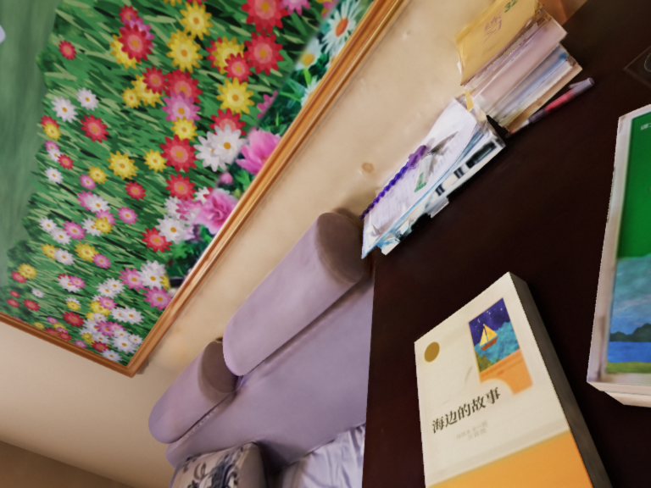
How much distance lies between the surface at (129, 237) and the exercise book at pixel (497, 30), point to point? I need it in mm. 1062 millimetres
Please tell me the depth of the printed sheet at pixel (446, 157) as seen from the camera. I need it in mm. 736 millimetres
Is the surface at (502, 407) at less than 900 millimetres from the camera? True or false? true
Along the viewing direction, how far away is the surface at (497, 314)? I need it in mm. 439 millimetres
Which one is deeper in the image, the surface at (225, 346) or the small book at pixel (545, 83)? the surface at (225, 346)
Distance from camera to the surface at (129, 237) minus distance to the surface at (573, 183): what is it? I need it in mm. 699 millimetres
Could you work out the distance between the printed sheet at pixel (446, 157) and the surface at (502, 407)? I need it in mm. 480 millimetres
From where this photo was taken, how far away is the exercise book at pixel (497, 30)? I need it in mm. 627 millimetres
